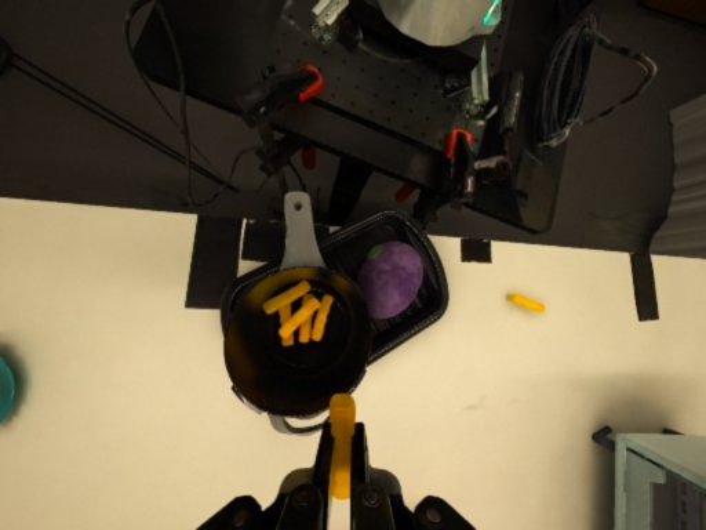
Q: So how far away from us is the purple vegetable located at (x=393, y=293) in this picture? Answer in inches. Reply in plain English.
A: About 8.1 inches from the camera.
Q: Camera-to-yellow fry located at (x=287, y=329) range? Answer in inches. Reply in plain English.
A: I'd say 8.7 inches.
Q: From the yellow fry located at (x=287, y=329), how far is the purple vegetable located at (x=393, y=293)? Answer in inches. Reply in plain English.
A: Looks like 4.6 inches.
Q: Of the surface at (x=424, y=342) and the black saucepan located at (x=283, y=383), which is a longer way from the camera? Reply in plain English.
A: It would be the surface at (x=424, y=342).
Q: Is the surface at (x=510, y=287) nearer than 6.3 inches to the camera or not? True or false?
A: False
